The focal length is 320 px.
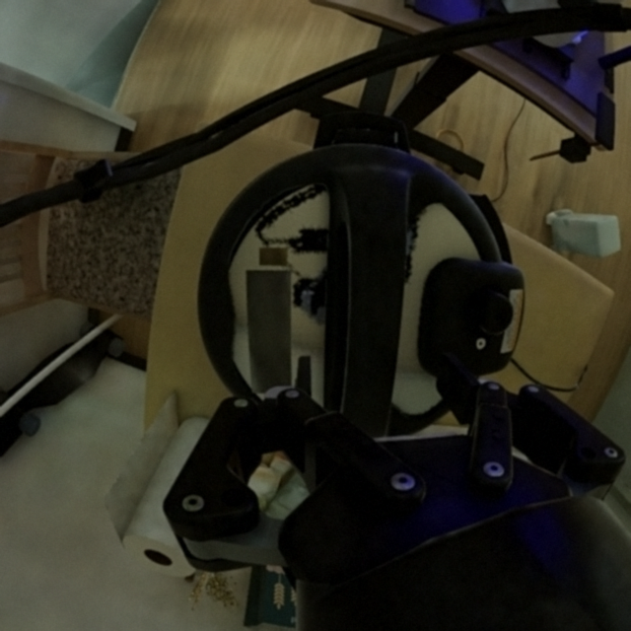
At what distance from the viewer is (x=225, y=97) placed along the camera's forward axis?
1027mm

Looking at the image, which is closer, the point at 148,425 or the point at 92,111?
the point at 148,425

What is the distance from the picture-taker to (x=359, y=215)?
6.86 inches

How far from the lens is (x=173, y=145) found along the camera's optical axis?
0.101 metres

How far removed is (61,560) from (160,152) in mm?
851

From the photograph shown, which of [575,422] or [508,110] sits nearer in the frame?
[575,422]

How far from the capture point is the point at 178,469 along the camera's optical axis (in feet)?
1.373

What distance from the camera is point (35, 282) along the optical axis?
0.697 meters

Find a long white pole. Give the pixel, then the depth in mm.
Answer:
(22,391), 582 mm

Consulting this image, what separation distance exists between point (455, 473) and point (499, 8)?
1.941ft

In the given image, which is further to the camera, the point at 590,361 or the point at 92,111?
the point at 590,361

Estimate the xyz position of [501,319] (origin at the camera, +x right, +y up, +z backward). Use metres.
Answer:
(0.129, -0.003, -0.198)

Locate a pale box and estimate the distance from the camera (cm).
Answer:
[600, 240], 86.3 cm

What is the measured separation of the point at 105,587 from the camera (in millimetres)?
407

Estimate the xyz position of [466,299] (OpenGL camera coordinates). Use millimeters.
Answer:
(108, 12, -213)

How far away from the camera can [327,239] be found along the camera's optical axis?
0.211 m

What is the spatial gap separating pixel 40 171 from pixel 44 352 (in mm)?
677

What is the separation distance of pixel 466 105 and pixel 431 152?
0.330m

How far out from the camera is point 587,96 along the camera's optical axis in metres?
0.324
